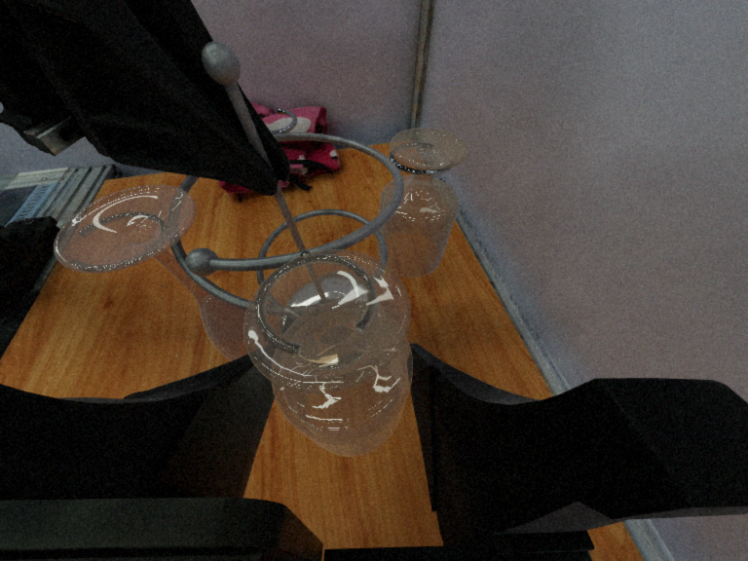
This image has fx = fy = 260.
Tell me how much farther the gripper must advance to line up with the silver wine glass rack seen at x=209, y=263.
0.7 centimetres.
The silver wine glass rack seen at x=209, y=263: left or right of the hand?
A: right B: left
B
